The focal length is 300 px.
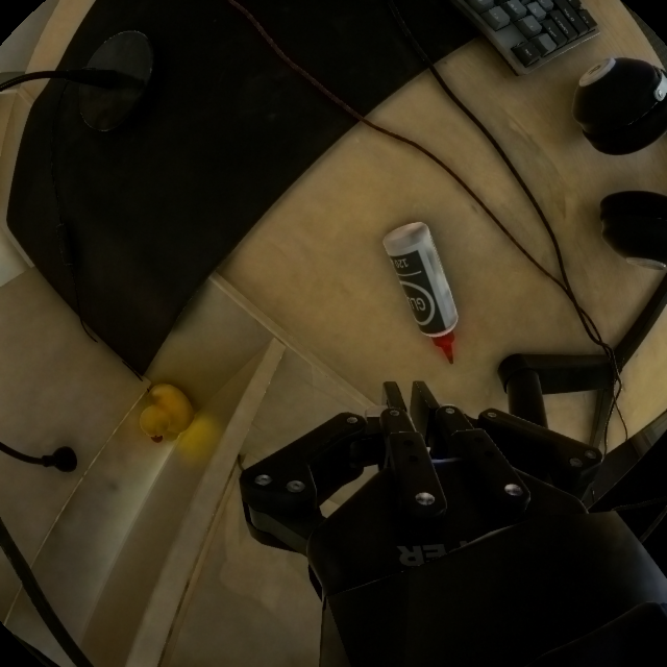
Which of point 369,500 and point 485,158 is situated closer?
point 369,500

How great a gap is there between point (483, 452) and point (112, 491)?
458 millimetres

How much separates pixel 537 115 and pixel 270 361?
35.4cm

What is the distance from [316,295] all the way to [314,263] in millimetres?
35

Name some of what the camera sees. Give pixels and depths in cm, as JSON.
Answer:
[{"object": "black cable", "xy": [572, 298], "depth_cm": 24.9}, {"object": "glue bottle", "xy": [425, 264], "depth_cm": 23.7}, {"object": "black monitor", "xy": [566, 369], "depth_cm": 28.4}, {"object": "headphones", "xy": [604, 131], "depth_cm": 12.6}, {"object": "yellow rubber duck", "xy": [161, 402], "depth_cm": 37.1}]

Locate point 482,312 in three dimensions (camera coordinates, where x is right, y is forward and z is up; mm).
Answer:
(157, 294, 23)

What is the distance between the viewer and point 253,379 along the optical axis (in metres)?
0.27

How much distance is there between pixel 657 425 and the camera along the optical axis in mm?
696

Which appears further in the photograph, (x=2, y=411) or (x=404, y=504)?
(x=2, y=411)

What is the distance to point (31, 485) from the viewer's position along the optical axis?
0.19 meters

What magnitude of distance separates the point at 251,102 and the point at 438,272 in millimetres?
227

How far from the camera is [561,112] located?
17.0 cm

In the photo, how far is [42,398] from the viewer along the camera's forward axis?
258 mm

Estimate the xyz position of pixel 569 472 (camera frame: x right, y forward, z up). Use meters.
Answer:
(0.079, 0.072, -0.046)

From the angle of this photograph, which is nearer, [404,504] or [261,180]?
[404,504]

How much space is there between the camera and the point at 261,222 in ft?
0.91

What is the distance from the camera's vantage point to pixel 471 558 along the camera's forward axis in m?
0.03

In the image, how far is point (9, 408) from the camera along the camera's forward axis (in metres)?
0.21
